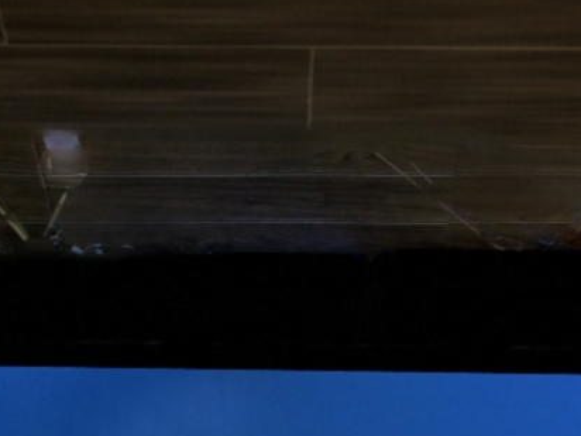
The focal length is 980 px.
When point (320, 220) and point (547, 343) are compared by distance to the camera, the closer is point (320, 220).
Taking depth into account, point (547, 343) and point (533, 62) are 2.5 feet apart.
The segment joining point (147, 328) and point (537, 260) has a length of 2.6 feet.
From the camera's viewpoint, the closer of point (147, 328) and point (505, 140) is point (505, 140).
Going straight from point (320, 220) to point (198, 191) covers 0.7 feet.
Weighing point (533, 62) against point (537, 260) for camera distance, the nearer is point (533, 62).
